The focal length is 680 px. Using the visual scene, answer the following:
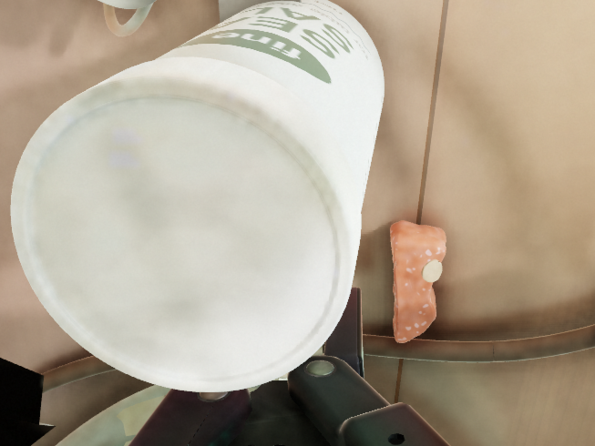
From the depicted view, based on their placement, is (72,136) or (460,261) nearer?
(72,136)

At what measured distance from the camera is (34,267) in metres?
0.086

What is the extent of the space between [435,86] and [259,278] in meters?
0.095

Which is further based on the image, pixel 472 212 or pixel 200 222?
pixel 472 212

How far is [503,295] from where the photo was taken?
0.181m

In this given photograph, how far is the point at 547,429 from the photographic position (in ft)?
0.645

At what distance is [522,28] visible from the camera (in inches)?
6.05

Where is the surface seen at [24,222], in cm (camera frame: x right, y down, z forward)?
(-3.2, 0.0, 8.4)

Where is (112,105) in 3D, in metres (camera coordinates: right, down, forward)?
(-0.020, -0.013, 0.077)

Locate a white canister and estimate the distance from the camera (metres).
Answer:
[233,185], 0.079 metres

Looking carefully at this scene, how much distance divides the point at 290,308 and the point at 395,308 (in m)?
0.097

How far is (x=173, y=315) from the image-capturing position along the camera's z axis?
0.286 ft

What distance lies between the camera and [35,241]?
0.085 meters

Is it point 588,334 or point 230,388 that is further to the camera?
point 588,334

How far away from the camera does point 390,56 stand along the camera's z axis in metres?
0.160

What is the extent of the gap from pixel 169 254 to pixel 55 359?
0.145 meters

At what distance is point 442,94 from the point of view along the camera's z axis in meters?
0.162

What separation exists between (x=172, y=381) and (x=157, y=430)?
1.8cm
